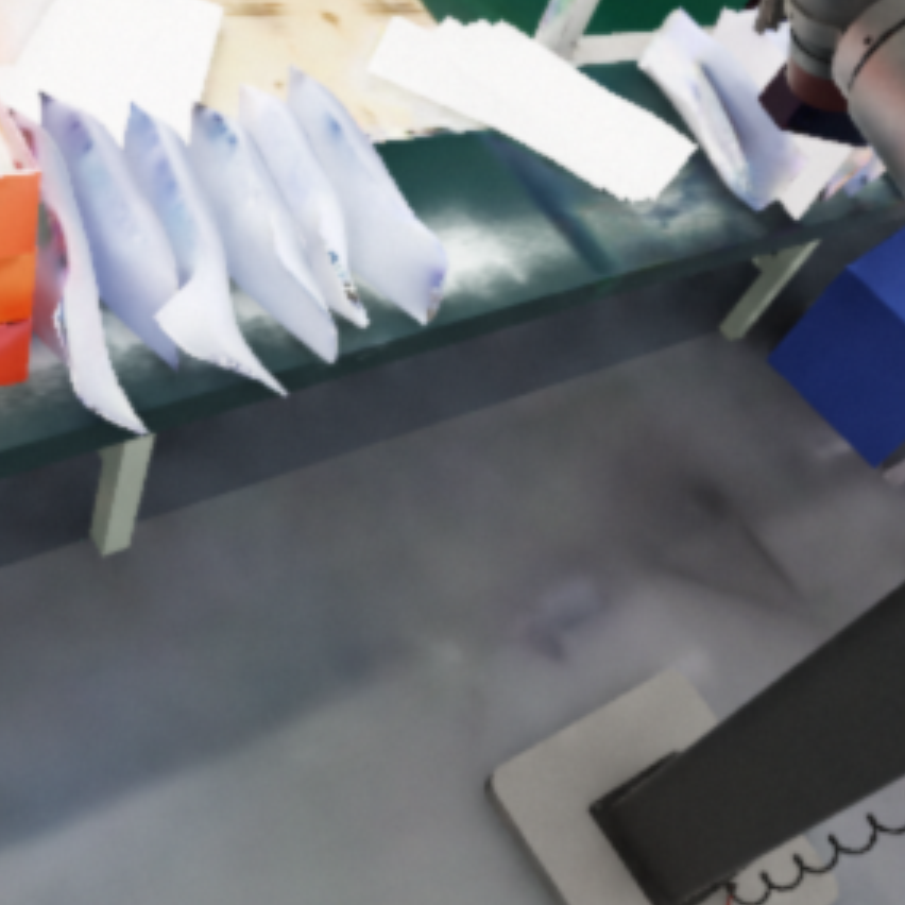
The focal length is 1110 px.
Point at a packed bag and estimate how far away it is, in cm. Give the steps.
Position in the image: (266, 256)
Edges: (212, 108), (293, 334)
Span in pixels = √((293 − 212)² + (334 − 108)²) = 240 px
Actual span ≈ 18.7 cm
Distance from the camera = focal length × actual span ÷ span in pixels = 1110 × 18.7 ÷ 240 = 86.5 cm
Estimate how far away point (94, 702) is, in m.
1.462
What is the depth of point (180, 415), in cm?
82.6
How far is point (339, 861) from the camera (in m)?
1.460
